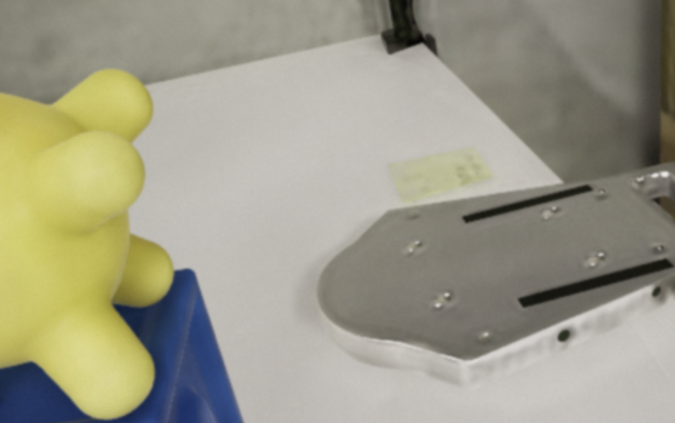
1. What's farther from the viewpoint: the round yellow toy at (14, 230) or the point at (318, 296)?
the point at (318, 296)
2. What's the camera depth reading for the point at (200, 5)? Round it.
1.04 metres
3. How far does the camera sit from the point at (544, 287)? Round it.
0.49 metres
